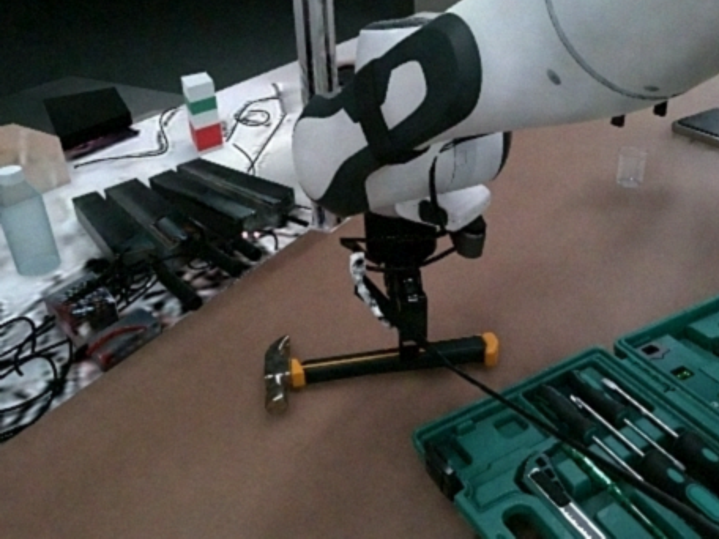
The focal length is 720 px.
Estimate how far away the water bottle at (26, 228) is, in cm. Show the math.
Actual size ≈ 16.4 cm
Endpoints: (8, 165), (40, 275)
Size in pixels = sqrt((40 - 8)^2 + (275 - 165)^2) = 115 px
Depth = focal length * actual size / size in pixels = 720 * 16.4 / 115 = 102.7 cm
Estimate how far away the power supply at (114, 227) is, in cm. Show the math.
Actual size ≈ 5.8 cm
Endpoints: (97, 245), (124, 217)
Size in pixels = sqrt((124 - 97)^2 + (245 - 217)^2) = 39 px
Depth = focal length * actual size / size in pixels = 720 * 5.8 / 39 = 107.1 cm
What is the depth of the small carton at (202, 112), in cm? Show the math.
Actual size ≈ 15.5 cm
Endpoints: (195, 74), (210, 152)
Size in pixels = sqrt((210 - 195)^2 + (152 - 74)^2) = 79 px
Depth = focal length * actual size / size in pixels = 720 * 15.5 / 79 = 141.3 cm
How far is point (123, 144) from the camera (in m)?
1.504
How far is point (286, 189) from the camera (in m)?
1.200
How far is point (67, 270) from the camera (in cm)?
106.2
